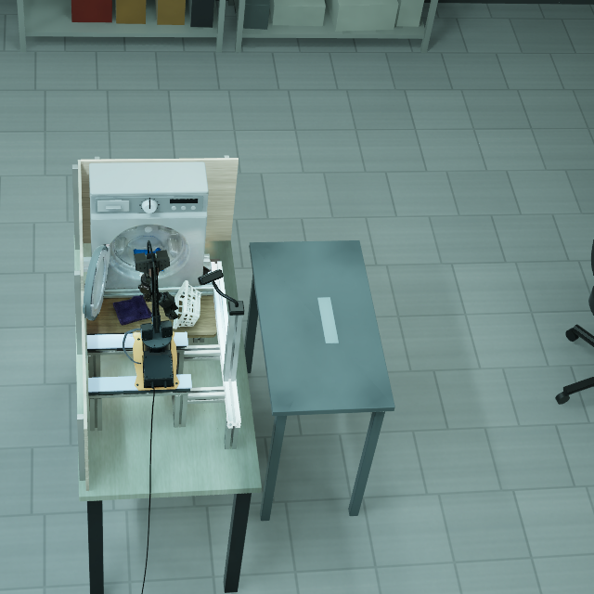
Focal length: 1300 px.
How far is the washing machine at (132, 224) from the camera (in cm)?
421.4
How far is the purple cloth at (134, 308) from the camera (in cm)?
465.5
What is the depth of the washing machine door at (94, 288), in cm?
417.4
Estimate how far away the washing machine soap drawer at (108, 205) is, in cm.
402.2
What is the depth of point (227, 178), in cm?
465.8
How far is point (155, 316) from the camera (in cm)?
409.5
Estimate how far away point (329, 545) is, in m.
4.93
